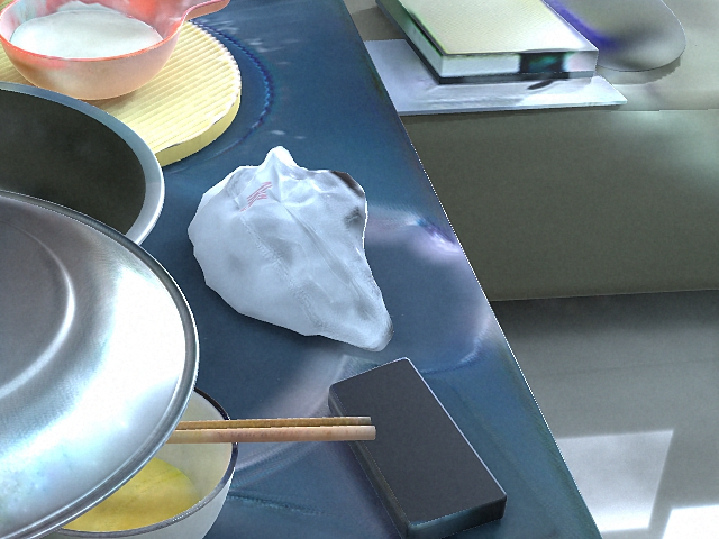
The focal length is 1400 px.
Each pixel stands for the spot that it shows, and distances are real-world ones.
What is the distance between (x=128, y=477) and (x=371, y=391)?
357 millimetres

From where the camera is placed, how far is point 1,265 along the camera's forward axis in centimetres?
73.0

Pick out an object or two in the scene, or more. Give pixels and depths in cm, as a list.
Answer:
- light brown chopstick (201, 435): 82.7 cm
- white plastic bag (283, 213): 107.7 cm
- wooden chopsticks (324, 422): 84.4 cm
- black rectangular block (442, 489): 90.7 cm

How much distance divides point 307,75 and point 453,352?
1.539 feet

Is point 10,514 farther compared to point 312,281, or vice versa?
point 312,281

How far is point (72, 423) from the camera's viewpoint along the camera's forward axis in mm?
650

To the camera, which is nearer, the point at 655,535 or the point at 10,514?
the point at 10,514

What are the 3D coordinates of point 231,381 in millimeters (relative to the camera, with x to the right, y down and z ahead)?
(-92, 81, 1011)

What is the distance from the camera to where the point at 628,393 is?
2.307m

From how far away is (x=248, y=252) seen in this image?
3.514ft

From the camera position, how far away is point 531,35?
2178 millimetres

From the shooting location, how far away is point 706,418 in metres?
2.270

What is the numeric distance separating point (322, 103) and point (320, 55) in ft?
0.361

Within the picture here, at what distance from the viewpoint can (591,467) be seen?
2.146 metres

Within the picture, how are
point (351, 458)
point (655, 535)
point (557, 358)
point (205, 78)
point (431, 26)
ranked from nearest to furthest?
1. point (351, 458)
2. point (205, 78)
3. point (655, 535)
4. point (431, 26)
5. point (557, 358)

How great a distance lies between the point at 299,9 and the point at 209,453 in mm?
806

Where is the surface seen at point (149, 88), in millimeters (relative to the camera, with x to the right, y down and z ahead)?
(-200, -173, 1337)

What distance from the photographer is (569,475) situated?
956mm
